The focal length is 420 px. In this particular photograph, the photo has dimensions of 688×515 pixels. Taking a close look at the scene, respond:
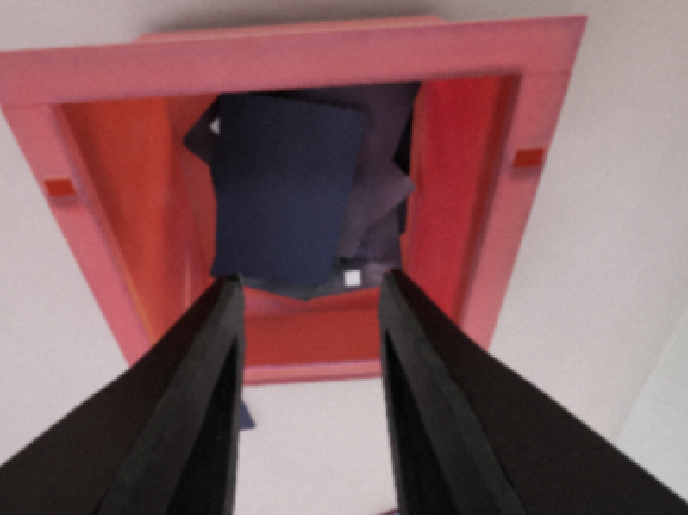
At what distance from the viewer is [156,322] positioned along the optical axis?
0.452 ft

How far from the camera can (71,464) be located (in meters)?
0.044

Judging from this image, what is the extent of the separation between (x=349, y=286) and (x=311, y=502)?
0.269 metres

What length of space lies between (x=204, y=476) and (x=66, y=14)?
0.157 m

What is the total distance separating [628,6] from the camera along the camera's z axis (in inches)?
6.16

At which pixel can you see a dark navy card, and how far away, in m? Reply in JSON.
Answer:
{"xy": [280, 162], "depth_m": 0.161}

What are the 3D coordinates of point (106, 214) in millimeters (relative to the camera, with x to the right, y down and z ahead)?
(-64, -12, 107)

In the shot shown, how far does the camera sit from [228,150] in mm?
156

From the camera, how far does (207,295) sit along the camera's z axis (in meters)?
0.086

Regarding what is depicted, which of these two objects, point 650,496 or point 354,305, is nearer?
point 650,496

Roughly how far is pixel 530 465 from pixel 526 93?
0.079 m

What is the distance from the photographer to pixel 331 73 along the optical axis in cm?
8.7

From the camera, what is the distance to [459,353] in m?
0.064

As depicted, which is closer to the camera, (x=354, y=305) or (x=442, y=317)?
(x=442, y=317)

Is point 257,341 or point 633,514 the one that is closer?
point 633,514

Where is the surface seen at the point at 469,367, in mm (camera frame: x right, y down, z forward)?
(18, 16, 61)

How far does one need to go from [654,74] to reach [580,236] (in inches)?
3.09

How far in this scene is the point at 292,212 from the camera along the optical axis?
176mm
